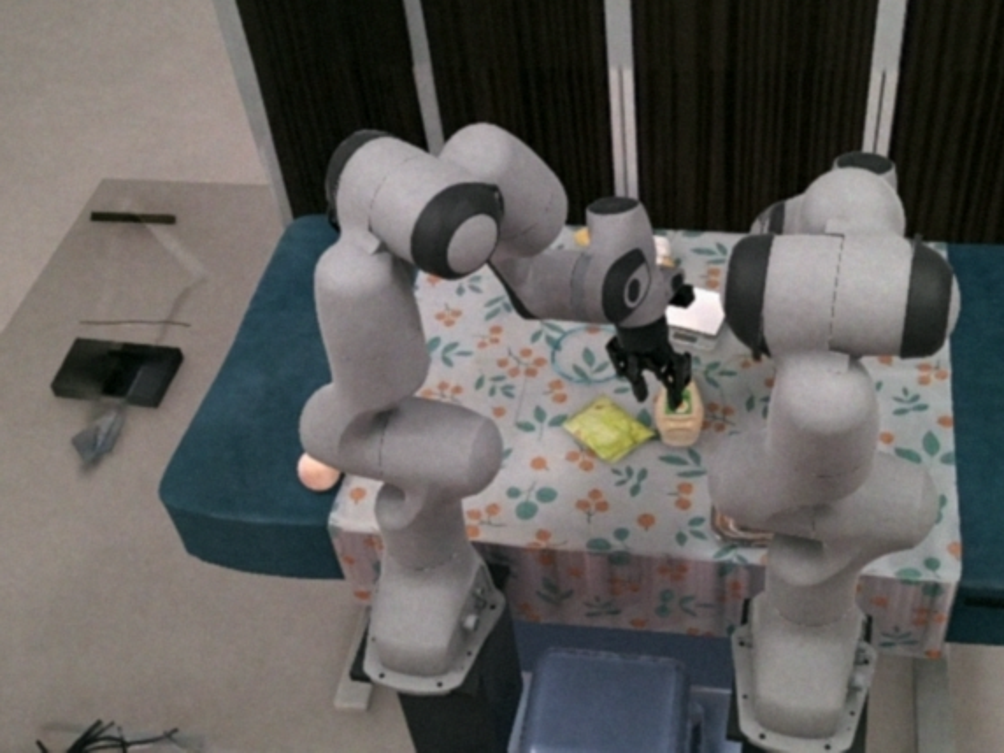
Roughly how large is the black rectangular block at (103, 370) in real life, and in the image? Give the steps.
Physical span ~ 29.2 cm
Edges: (61, 366), (173, 378)
Span in pixels = sqrt((173 - 61)**2 + (378 - 366)**2) = 113 px
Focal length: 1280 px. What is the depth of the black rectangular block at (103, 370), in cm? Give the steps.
Depth = focal length * physical span / span in pixels = 1280 * 29.2 / 113 = 330.8 cm
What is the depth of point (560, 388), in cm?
206.2
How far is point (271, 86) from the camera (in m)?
2.361
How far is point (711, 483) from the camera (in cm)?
145.2
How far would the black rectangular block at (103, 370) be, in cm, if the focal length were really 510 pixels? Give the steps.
Depth = focal length * physical span / span in pixels = 510 * 29.2 / 113 = 131.8 cm
